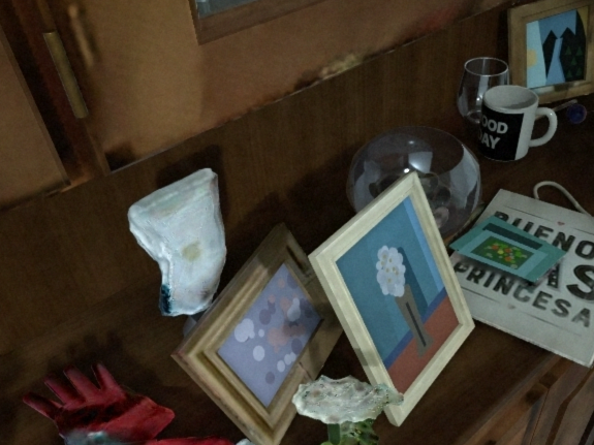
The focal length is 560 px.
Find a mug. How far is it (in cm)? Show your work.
Position in the image: (516, 128)
Edge pixels: (479, 119), (555, 128)
Apparent span = sqrt((555 - 479)^2 + (128 - 119)^2) = 77 px
Real span: about 10.9 cm
Distance from the camera = focal length * real span / apparent span = 560 * 10.9 / 77 = 79.3 cm
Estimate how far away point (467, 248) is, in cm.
70.0
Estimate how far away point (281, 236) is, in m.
0.592
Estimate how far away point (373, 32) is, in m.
0.362
